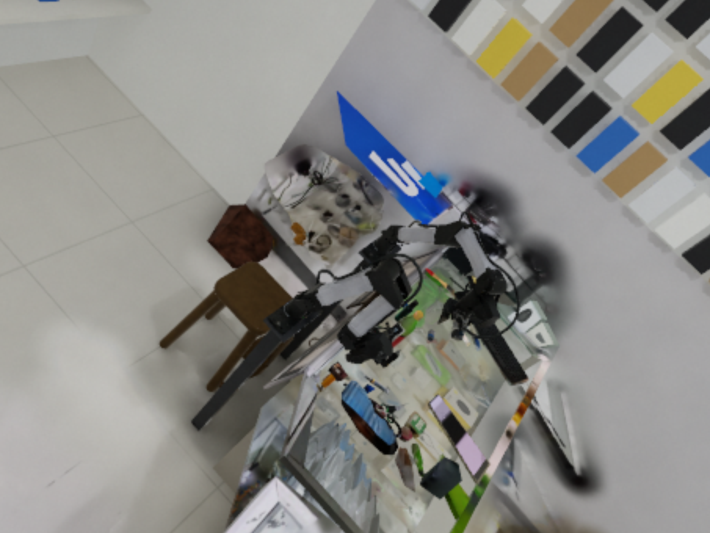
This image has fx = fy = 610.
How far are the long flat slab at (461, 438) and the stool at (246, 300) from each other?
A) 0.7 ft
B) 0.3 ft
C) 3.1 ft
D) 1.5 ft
C) 3.1 ft

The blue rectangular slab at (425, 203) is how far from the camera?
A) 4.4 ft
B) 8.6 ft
B) 8.6 ft

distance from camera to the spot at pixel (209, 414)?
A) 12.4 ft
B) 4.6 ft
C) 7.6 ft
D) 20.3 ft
C) 7.6 ft

